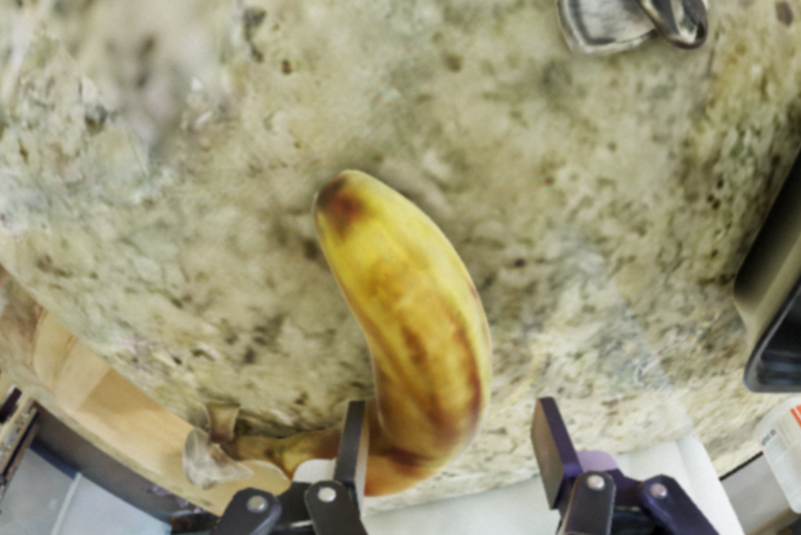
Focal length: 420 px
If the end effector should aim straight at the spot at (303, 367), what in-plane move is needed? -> Adjust 5.9 centimeters to the left and 0.6 centimeters up.
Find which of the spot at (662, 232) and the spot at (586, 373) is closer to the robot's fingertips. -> Should be the spot at (586, 373).
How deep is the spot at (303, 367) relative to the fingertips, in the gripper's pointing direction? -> Around 1.8 centimeters to go.
